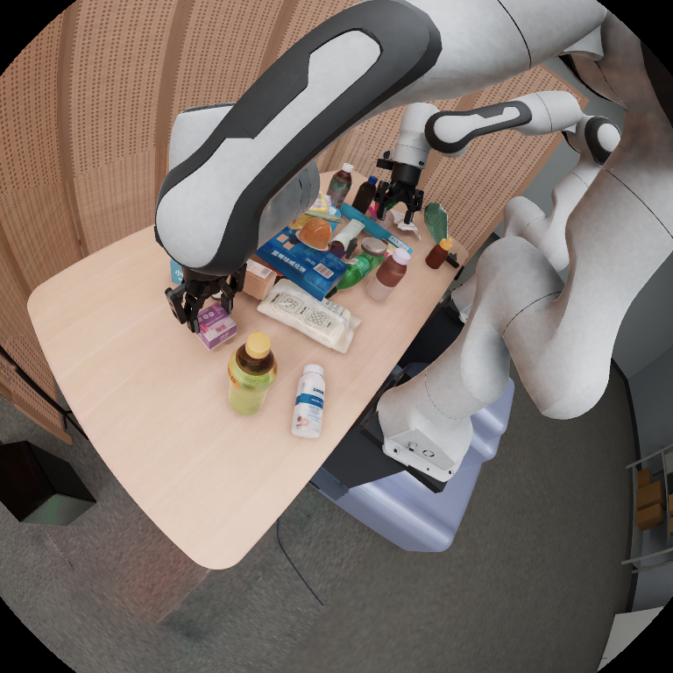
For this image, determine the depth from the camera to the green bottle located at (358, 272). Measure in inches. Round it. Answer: 28
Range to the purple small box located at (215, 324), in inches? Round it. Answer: 18
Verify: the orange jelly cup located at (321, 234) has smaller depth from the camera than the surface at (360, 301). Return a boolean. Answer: true
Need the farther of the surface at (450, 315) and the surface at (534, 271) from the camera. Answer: surface at (450, 315)
